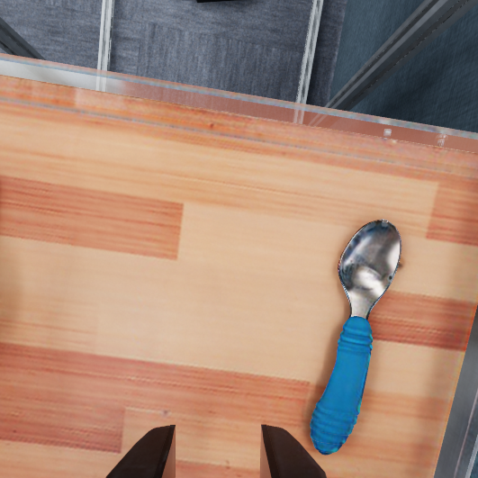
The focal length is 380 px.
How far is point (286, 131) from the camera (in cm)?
20.0
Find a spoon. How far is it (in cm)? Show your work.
Position in the image: (377, 266)
Edges: (318, 451), (380, 219)
Apparent size = sqrt((380 - 318)^2 + (451 - 219)^2) = 240 px
Physical size ≈ 13.7 cm
Depth = focal length * physical size / apparent size = 380 * 13.7 / 240 = 21.7 cm
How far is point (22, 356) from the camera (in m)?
0.22
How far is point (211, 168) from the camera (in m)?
0.20
